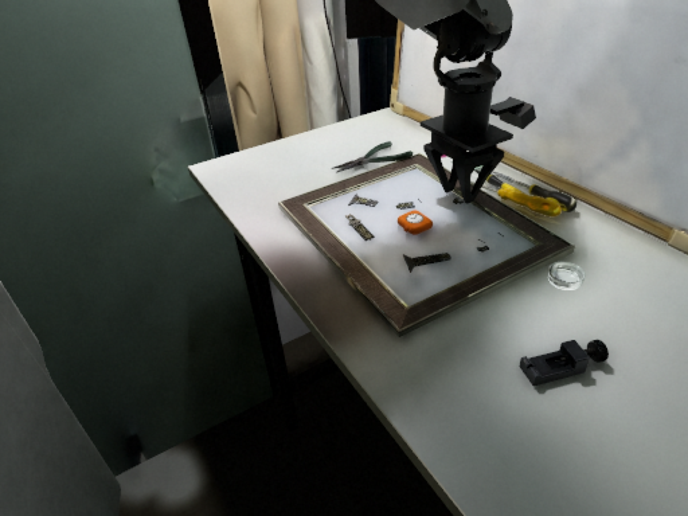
* **the orange watch at (410, 223) z distance from camera:** 63.8 centimeters.
* **the brown framed white board at (469, 282) z distance from camera:** 55.3 centimeters.
* **the watch band at (441, 258) z distance from camera:** 59.3 centimeters.
* **the yellow screwdriver at (554, 207) z distance from camera:** 64.3 centimeters.
* **the green handled pliers at (364, 160) z distance from camera:** 79.9 centimeters.
* **the surface at (434, 221) z distance from camera:** 66.0 centimeters.
* **distance to the surface at (188, 94) minus distance to the small clear cup at (556, 270):** 27.8 centimeters.
